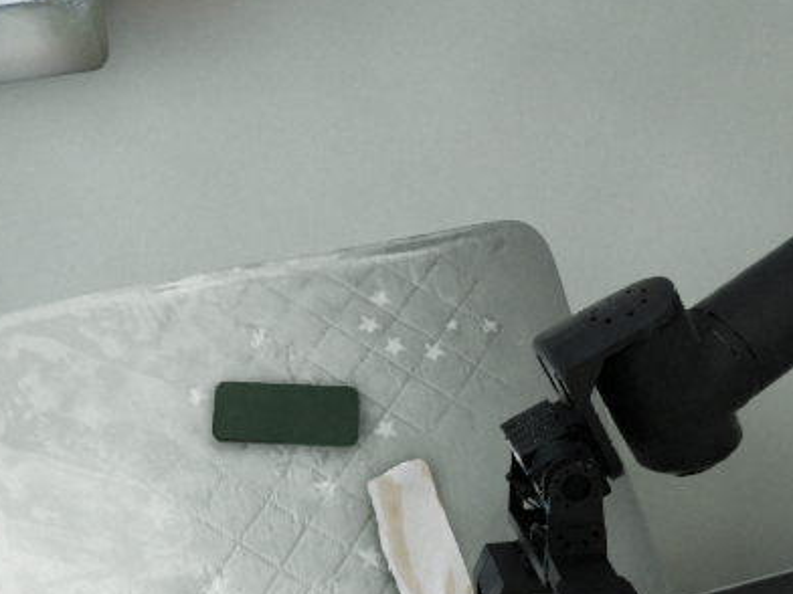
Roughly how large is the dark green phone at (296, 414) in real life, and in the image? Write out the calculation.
Real size ≈ 15.6 cm
Edge pixels: (214, 411), (358, 417)
Size in pixels = √((358 - 214)² + (417 - 411)²) = 144 px
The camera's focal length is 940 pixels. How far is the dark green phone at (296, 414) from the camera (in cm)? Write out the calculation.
Distance = focal length · real size / size in pixels = 940 · 15.6 / 144 = 101.8 cm
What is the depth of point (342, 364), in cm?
105.6
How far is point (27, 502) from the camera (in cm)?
98.4
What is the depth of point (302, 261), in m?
1.10
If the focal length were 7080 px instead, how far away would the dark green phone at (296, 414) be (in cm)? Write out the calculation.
Distance = focal length · real size / size in pixels = 7080 · 15.6 / 144 = 767.0 cm
